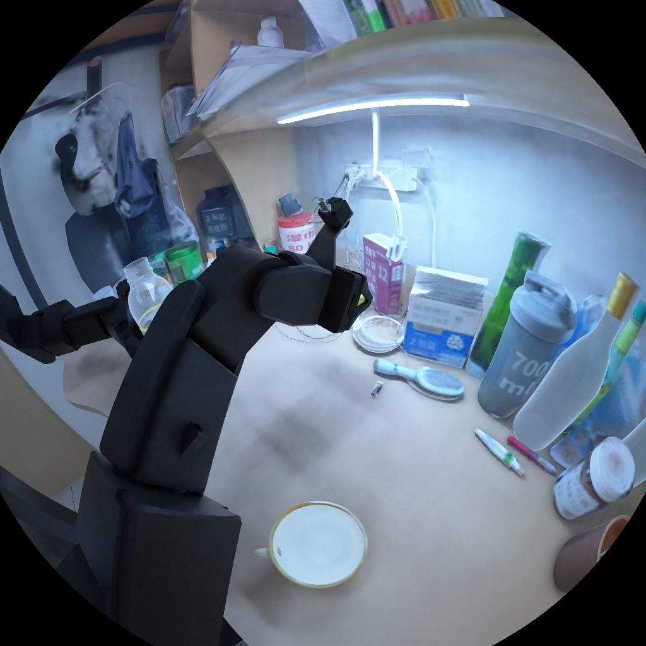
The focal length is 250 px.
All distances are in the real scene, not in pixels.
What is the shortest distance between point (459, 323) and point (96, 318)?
0.679m

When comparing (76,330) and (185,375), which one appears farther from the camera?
(76,330)

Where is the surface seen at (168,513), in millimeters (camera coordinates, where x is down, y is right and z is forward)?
(96, -78, 83)

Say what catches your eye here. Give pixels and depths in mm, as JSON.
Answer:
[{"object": "round white rimmed dish", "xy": [376, 340], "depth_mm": 463}, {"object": "light blue hairbrush", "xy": [430, 383], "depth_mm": 361}, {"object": "glass bottle", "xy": [559, 387], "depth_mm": 195}, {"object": "grey shaker bottle", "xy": [520, 350], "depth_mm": 236}, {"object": "cream mug", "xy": [313, 536], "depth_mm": 213}]

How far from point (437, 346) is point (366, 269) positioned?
0.227 meters

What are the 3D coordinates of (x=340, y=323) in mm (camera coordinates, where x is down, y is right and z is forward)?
(0, 18, 255)

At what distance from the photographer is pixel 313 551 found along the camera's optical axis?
198 mm

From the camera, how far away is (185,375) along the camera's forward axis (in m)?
0.144

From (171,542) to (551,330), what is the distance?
35.9 cm

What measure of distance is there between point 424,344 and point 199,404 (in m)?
0.365

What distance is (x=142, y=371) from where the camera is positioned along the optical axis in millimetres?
133

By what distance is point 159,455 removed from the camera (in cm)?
11.5

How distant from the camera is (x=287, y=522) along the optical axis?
0.195m

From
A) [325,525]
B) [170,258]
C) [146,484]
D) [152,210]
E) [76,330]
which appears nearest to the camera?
[146,484]

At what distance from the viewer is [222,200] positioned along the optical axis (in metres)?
0.667

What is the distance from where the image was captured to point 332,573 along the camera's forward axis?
0.160 metres

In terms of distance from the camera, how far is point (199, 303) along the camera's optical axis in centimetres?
16.7

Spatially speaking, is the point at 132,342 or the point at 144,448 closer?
the point at 144,448
